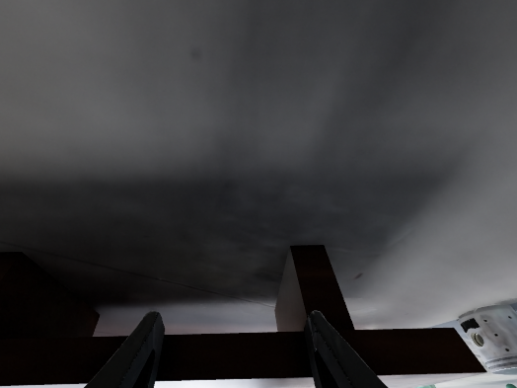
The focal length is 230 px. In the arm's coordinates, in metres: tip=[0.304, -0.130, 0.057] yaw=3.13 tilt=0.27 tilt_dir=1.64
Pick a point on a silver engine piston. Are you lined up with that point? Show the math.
Silver engine piston: pixel (486, 333)
Spot straight below the gripper: (231, 217)
Offset right in the picture ≈ 0.284 m
Offset up in the picture ≈ -0.171 m
Picture right, in the arm's axes = (cos(yaw), sin(yaw)) = (cos(3.13), sin(3.13)) = (-1.000, 0.012)
Picture up, in the arm's axes = (-sin(yaw), cos(yaw)) = (-0.012, -1.000)
Move = offset right · picture right + offset up · picture up = 0.284 · (-1.000, 0.012) + (-0.171) · (-0.012, -1.000) = (-0.282, 0.174) m
Target = tip + move = (0.304, -0.130) + (-0.282, 0.174) = (0.022, 0.044) m
Distance to move = √((-0.282)² + 0.174²) = 0.331 m
Lined up (within 0.02 m)? 0.331 ≥ 0.02, so no
